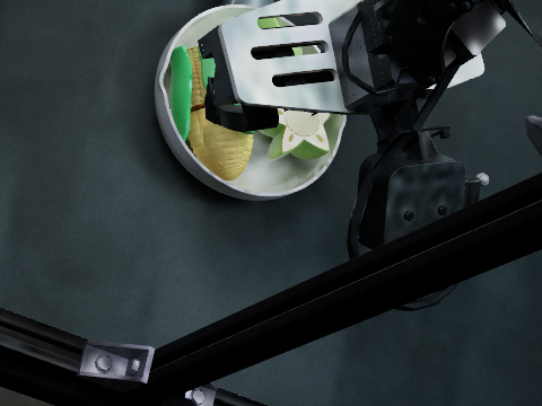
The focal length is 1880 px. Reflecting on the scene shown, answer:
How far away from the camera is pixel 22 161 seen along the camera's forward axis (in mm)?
1029

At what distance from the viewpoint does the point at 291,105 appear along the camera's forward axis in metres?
0.908

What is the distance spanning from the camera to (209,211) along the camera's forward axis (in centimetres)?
107.9

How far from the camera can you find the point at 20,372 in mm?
997

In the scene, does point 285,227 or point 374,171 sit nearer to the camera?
point 374,171

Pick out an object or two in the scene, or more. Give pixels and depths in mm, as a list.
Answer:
- toy vegetable (200, 99): 1051 mm

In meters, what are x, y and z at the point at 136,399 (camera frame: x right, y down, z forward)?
(-0.073, 0.107, 1.018)

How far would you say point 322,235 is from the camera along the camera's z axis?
1113mm

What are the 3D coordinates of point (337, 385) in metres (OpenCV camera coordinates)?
(0.038, 0.106, 1.091)

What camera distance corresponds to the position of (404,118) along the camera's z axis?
2.969 ft

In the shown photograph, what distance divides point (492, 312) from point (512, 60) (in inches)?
6.84

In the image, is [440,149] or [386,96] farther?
[440,149]

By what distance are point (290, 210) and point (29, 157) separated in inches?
6.51

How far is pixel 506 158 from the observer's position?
1.198 meters

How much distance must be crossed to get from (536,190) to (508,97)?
1.674 ft

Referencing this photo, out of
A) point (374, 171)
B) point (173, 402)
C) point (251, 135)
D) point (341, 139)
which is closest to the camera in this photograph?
point (374, 171)

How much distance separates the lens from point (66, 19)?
3.497 feet

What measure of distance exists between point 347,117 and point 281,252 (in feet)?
0.336
